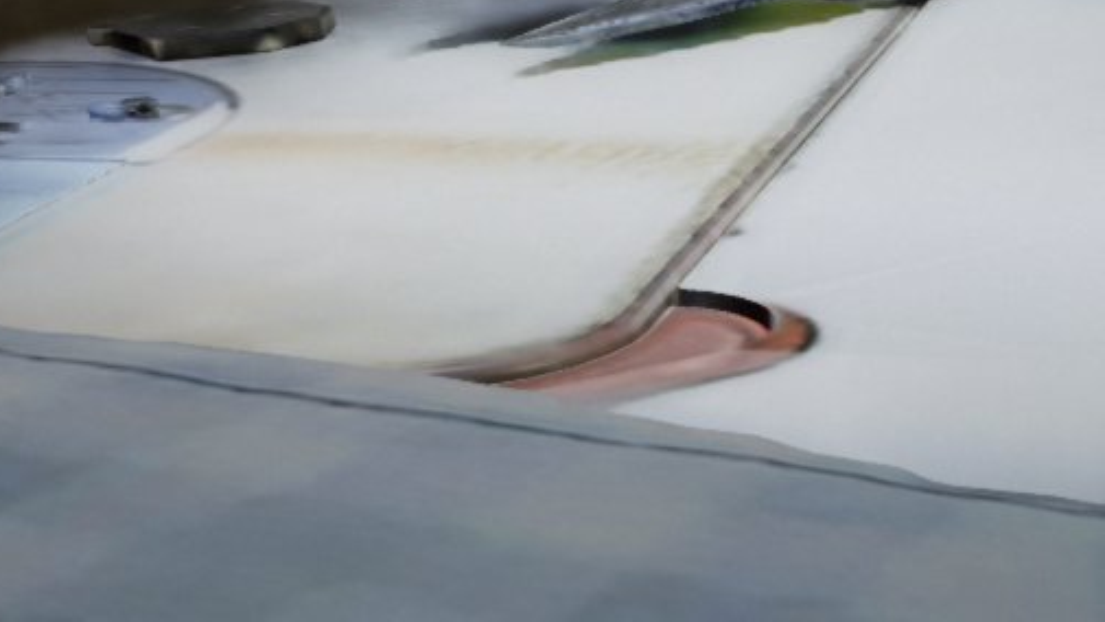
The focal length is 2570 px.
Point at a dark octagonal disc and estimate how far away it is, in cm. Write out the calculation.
Location: (202, 25)
Edge pixels: (88, 41), (334, 20)
Span in the image = √((334 - 88)² + (41 - 20)²) = 247 px
True span ≈ 2.7 cm
Depth = focal length · true span / span in the image = 2570 · 2.7 / 247 = 28.1 cm
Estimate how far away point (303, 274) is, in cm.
18.6
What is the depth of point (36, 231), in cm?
20.3
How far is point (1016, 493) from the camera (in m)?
0.13
